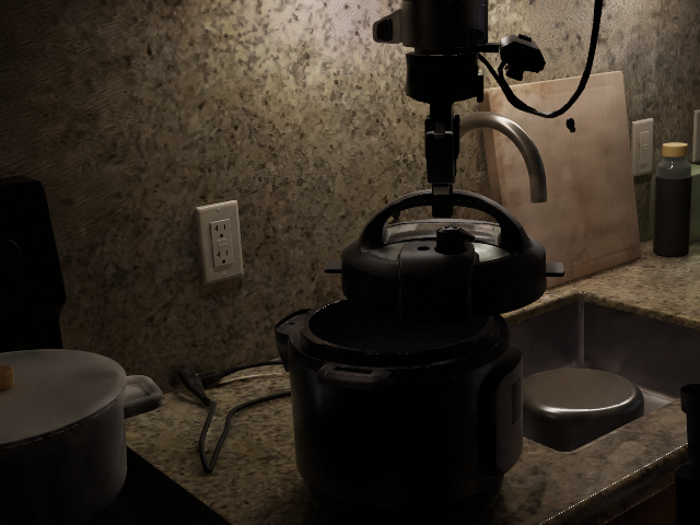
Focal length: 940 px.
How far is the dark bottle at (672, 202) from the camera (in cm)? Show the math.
Real size ≈ 20.0 cm
Edges: (670, 257), (674, 157)
Apparent size = √((674 - 670)² + (257 - 157)²) = 100 px
Depth = focal length · real size / apparent size = 940 · 20.0 / 100 = 188.0 cm
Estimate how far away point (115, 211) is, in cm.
126.6
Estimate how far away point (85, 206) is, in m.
1.24
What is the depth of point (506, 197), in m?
1.66
